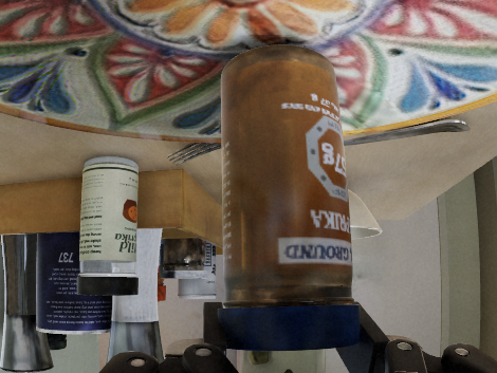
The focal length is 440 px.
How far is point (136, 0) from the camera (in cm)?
12.9
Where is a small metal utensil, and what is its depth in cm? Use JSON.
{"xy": [396, 133], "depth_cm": 25.4}
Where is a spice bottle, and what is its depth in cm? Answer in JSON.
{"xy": [282, 172], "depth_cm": 13.7}
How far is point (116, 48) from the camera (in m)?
0.160
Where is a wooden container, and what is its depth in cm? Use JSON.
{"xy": [19, 203], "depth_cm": 40.4}
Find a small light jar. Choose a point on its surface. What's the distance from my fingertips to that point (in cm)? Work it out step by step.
Where the fingertips would meet: at (279, 322), depth: about 17.2 cm
Small light jar: at (118, 222), depth: about 33.0 cm
Forward = object depth - fingertip depth = 33.0 - 17.2 = 15.8 cm
Right of the fingertips: about -10.0 cm
Down from the fingertips: about -5.0 cm
Straight-line distance = sqrt(forward^2 + right^2 + down^2) = sqrt(15.8^2 + (-10.0)^2 + (-5.0)^2) = 19.4 cm
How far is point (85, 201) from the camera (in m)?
0.333
